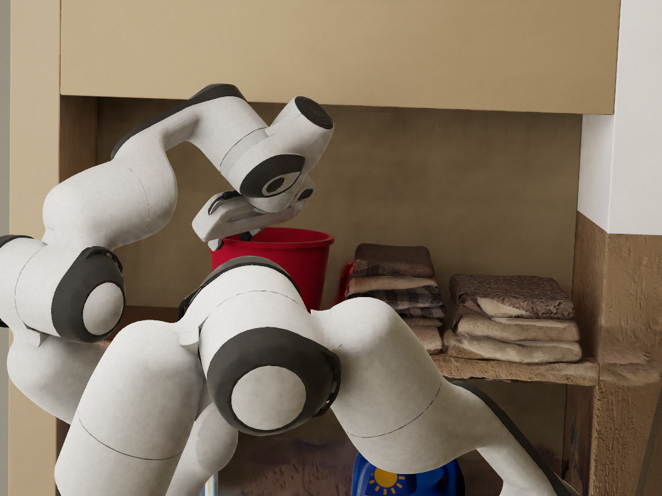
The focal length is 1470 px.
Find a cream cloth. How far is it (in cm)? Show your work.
Position in the image: (423, 287)
Edges: (349, 278), (436, 281)
Apparent size = √((436 - 349)² + (281 - 278)²) = 87 px
Physical size ≈ 14.3 cm
Depth = focal length · physical size / apparent size = 1470 · 14.3 / 87 = 241.6 cm
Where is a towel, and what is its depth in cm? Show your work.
Position in the image: (499, 295)
Edges: (450, 294), (570, 298)
Apparent size = √((570 - 450)² + (298 - 294)²) = 120 px
Physical size ≈ 20.3 cm
Depth = focal length · physical size / apparent size = 1470 · 20.3 / 120 = 248.7 cm
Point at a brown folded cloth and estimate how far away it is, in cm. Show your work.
Position in the image: (406, 263)
Edges: (354, 259), (431, 261)
Apparent size = √((431 - 354)² + (261 - 259)²) = 77 px
Physical size ≈ 12.6 cm
Depth = focal length · physical size / apparent size = 1470 · 12.6 / 77 = 240.5 cm
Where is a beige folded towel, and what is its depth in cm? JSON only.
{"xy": [472, 347], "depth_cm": 230.9}
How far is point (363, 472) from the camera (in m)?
2.40
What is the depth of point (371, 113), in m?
2.61
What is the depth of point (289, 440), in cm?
269.8
